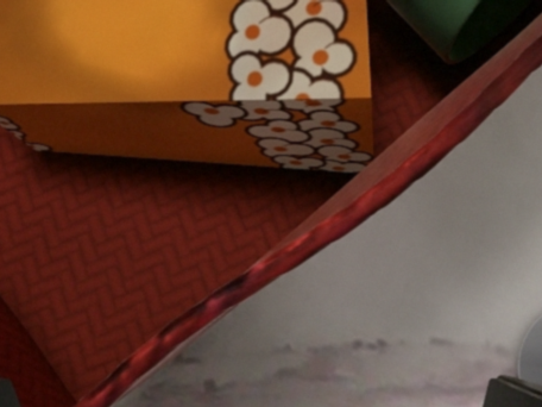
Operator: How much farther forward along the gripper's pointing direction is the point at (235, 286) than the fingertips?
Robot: 53 millimeters
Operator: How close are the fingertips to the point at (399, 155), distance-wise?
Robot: 102 millimeters
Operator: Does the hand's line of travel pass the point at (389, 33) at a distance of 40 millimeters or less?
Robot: nope
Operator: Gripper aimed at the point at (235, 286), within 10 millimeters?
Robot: nope
